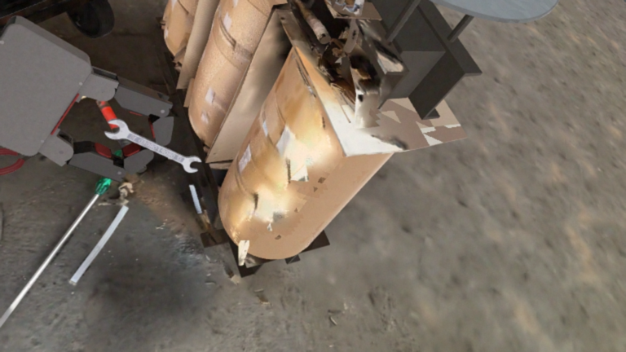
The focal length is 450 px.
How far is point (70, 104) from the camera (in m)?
0.68
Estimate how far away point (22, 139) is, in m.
0.68
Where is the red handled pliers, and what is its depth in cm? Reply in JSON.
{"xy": [7, 169], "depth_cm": 98.8}
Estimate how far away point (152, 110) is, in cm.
74.1
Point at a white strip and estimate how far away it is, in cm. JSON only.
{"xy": [112, 228], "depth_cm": 102.3}
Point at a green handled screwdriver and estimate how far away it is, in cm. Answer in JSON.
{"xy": [102, 182], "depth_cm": 104.2}
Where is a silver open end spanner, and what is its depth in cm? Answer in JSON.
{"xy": [125, 129], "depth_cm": 73.6}
